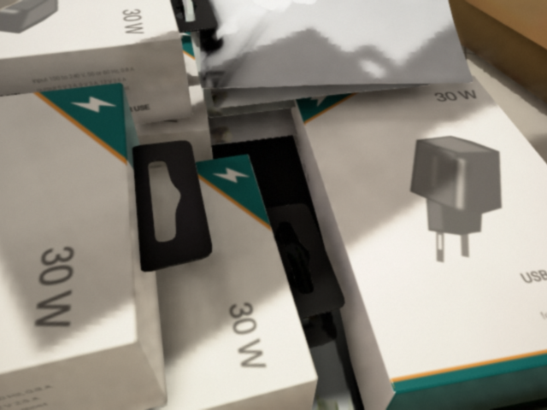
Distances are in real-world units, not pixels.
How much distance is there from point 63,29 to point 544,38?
1.663 ft

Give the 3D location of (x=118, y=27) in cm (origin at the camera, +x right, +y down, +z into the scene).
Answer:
(-6.1, -7.0, 18.2)

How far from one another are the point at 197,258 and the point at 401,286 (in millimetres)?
69

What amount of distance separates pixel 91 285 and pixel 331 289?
8.2cm

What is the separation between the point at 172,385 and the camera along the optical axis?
12.5cm

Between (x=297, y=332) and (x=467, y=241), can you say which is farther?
(x=467, y=241)

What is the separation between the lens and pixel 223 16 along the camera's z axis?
226 mm

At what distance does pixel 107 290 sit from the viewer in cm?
10.2

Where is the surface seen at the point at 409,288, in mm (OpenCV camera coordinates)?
(45, 27, 146)

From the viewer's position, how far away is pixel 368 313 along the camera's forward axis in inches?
5.53

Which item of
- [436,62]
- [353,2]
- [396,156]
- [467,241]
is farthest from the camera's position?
[353,2]

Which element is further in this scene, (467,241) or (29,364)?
(467,241)

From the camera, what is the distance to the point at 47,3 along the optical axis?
0.20m

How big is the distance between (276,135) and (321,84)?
0.110 ft

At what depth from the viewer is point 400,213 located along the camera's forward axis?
0.17 meters

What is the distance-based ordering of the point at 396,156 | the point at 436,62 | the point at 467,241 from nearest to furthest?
the point at 467,241, the point at 396,156, the point at 436,62

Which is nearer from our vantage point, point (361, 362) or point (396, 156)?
point (361, 362)

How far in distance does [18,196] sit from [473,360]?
0.13m

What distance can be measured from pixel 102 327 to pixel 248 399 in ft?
0.16

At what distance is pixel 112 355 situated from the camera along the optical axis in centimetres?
9.6

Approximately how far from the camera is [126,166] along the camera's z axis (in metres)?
0.13

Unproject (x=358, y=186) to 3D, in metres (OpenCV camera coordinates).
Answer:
(0.034, -0.007, 0.177)

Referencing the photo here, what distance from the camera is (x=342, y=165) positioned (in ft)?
0.61
